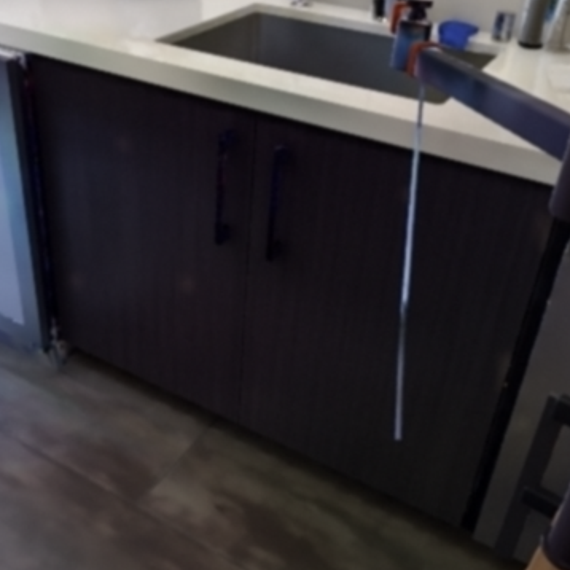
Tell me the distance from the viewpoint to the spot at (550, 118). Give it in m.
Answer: 0.53m.
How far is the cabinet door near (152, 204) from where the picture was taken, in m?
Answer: 1.45m.
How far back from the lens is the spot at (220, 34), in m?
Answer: 1.57m.
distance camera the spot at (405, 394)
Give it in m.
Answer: 1.37m.
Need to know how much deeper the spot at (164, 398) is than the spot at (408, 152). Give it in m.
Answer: 0.67m.
